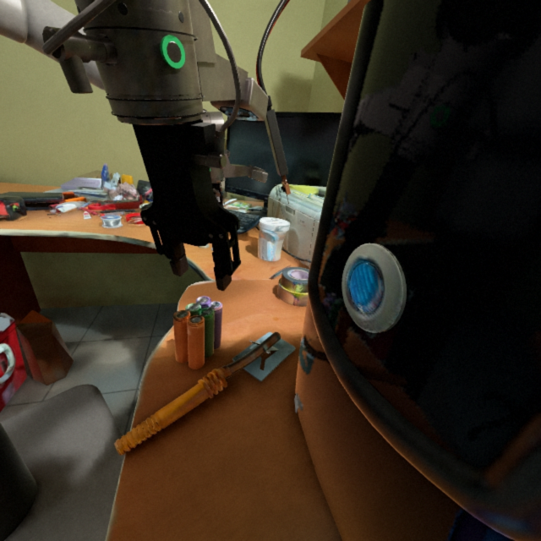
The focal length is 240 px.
From the lens, the point at (177, 416) is about twenty-one centimetres away.
From the lens, the flat metal plate @ (281, 354) is about thirty-one centimetres away.
From the lens, the orange soldering iron @ (154, 422) is about twenty-one centimetres away.
From the lens, the pale lavender box @ (81, 181) is about ninety-three centimetres away.
From the lens, the pink rag @ (126, 188) is about ninety-eight centimetres away.
From the lens, the point at (493, 267) is about seven centimetres away.
